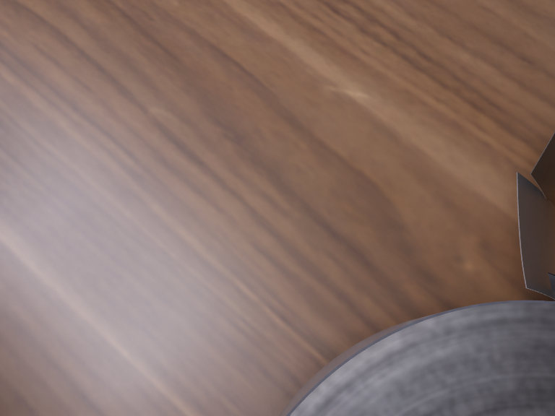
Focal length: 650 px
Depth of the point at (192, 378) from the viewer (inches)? 7.4in
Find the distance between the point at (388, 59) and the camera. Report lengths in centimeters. 21.2cm
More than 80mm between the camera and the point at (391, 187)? yes
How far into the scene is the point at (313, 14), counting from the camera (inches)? 8.6in
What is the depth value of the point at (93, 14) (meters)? 0.221m
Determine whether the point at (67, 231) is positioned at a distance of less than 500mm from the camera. yes
